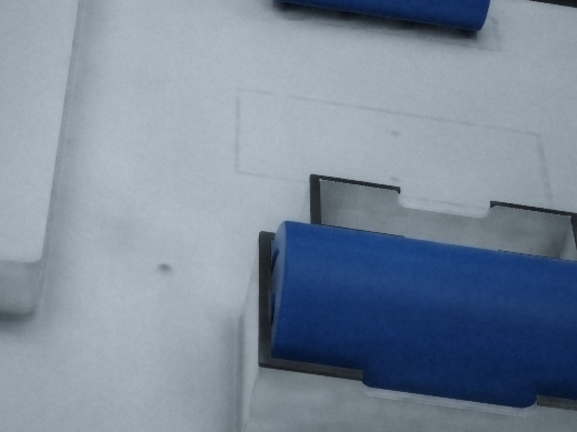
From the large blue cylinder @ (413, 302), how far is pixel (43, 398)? 66 mm
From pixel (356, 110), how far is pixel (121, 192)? 66 mm
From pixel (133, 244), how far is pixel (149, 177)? 24 mm
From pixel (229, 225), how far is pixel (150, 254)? 20 mm
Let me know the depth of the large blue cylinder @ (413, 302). 368 mm
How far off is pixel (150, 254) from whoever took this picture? 417 mm
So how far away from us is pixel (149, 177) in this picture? 438 mm
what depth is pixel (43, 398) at 377 mm
